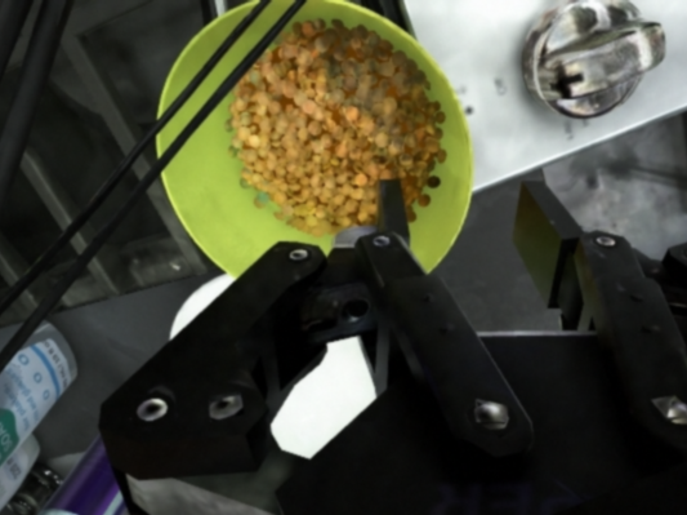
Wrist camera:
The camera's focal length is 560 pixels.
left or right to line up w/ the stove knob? right
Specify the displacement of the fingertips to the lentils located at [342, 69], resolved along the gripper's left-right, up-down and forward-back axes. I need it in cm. 3.6 centimetres to the left, then 2.7 centimetres up, then 7.2 centimetres forward
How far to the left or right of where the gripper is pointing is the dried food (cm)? 3.8 centimetres to the left
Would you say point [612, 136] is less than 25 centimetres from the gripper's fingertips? yep
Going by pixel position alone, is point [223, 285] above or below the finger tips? below
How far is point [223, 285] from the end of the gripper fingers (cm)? approximately 21.6 centimetres
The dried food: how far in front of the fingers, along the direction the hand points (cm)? approximately 7.0 centimetres
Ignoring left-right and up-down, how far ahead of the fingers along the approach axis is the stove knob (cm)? approximately 7.3 centimetres
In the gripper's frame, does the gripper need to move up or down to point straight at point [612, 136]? down
